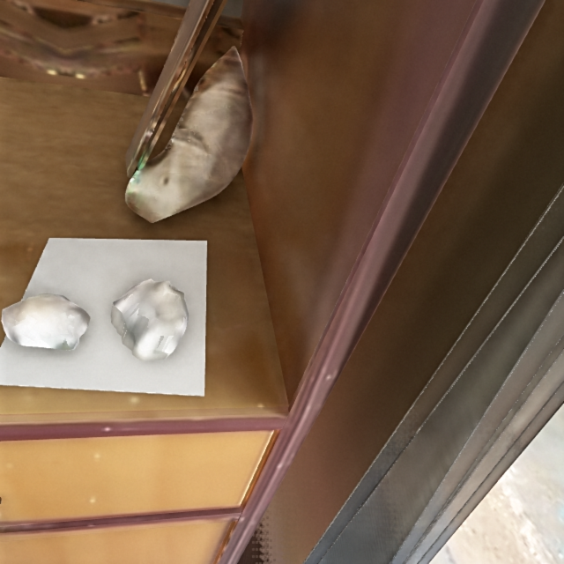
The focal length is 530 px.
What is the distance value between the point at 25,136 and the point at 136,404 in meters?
0.29

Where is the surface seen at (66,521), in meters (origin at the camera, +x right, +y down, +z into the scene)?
(-0.170, 0.189, 0.418)

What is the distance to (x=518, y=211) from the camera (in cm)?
22.4

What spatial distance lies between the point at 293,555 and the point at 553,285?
42.6 centimetres

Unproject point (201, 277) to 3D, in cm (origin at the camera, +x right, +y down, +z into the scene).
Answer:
(-6.1, -0.4, 40.2)

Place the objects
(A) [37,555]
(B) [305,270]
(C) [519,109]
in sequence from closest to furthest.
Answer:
(C) [519,109] < (B) [305,270] < (A) [37,555]

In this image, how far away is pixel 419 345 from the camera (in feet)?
1.00

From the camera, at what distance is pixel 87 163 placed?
18.51 inches

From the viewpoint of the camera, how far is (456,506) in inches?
18.35

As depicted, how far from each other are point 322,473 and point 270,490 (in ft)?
0.19

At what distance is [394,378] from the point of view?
334 mm

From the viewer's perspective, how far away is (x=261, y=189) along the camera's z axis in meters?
0.44

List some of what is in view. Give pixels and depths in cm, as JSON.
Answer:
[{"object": "crumpled bag", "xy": [172, 185], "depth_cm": 40.9}]

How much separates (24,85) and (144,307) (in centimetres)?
33.7

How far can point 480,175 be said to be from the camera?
25.0 cm

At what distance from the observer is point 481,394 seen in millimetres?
343

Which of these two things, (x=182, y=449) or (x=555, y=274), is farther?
(x=182, y=449)

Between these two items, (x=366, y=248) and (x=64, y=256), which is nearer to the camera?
(x=366, y=248)
